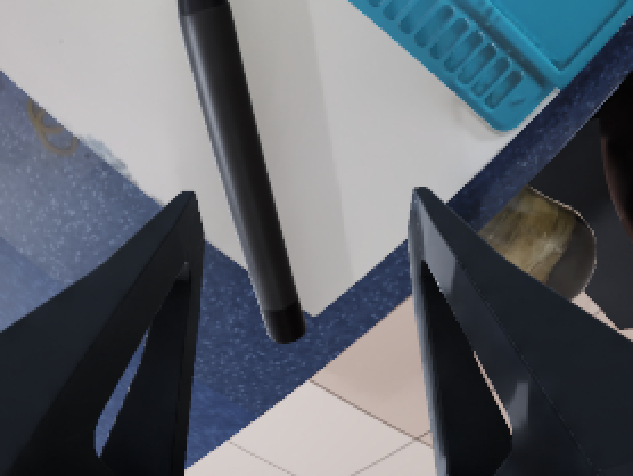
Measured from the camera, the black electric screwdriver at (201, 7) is 15 cm away.
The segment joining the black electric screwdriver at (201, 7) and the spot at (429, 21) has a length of 7 cm.
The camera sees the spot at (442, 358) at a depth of 10 cm.
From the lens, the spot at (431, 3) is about 16 cm away.
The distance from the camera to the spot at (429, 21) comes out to 16 cm.
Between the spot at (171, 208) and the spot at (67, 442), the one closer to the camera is the spot at (67, 442).
